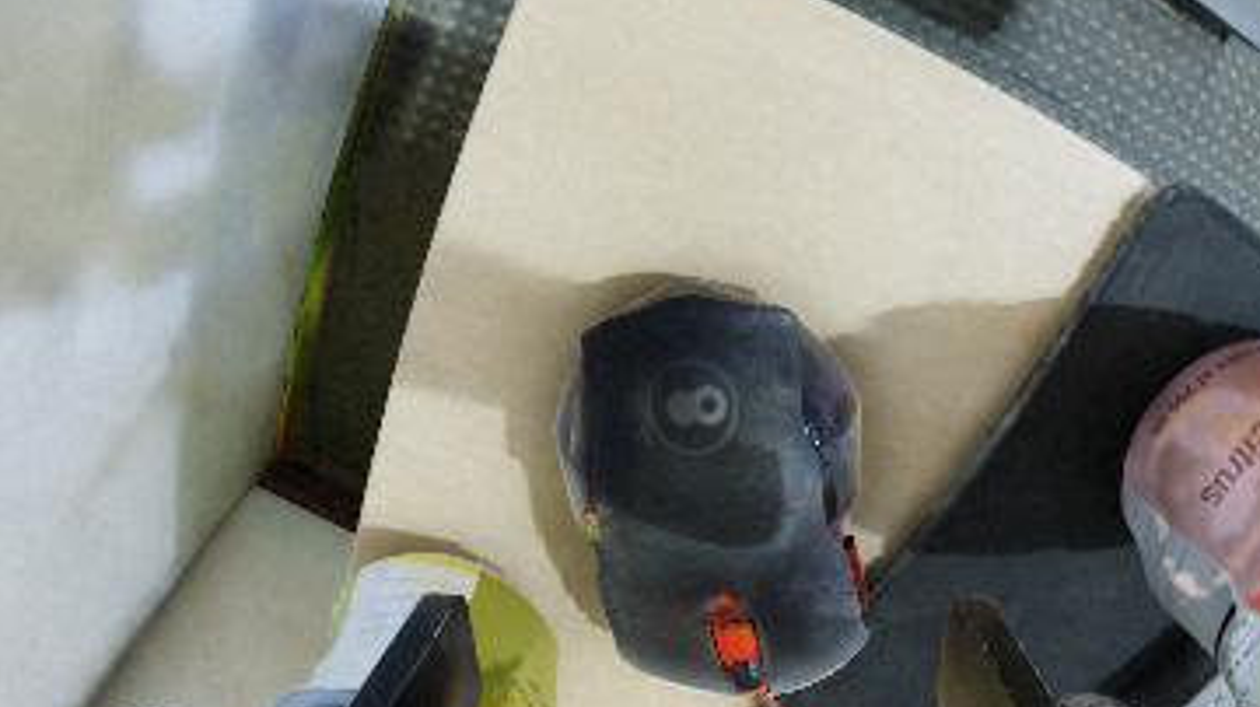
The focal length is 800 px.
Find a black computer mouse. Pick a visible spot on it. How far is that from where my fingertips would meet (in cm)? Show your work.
Where the fingertips would meet: pixel (707, 623), depth ≈ 12.7 cm
Black computer mouse: pixel (656, 414), depth ≈ 15.3 cm
Ahead = object depth - fingertip depth = 15.3 - 12.7 = 2.6 cm
Right of the fingertips ≈ -1.0 cm
Down from the fingertips ≈ -3.2 cm
Straight-line distance = sqrt(ahead^2 + right^2 + down^2) = sqrt(2.6^2 + (-1.0)^2 + (-3.2)^2) = 4.2 cm
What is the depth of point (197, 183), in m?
0.578
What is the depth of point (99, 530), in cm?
56.3
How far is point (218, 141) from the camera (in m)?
0.587
